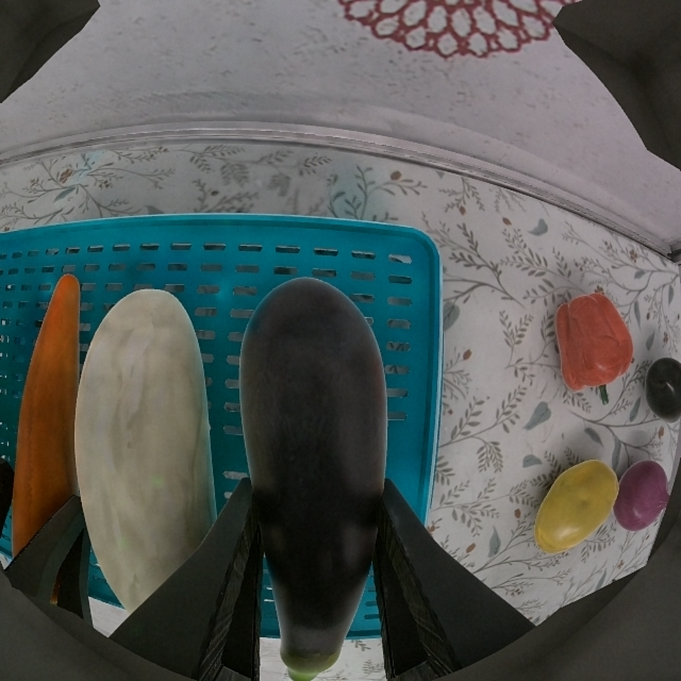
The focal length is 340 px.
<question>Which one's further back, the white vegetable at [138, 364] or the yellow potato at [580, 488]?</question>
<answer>The yellow potato is the more distant one.</answer>
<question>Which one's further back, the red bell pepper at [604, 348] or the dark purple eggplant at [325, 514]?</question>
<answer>The red bell pepper is the more distant one.</answer>
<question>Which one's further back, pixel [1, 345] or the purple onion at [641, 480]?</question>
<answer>The purple onion at [641, 480] is the more distant one.</answer>
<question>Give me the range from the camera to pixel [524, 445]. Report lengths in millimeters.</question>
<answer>It's roughly 242 mm from the lens.</answer>
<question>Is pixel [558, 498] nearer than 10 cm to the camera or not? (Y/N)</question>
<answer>N.</answer>
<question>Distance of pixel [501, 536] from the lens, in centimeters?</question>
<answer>Maybe 23.4 cm.</answer>
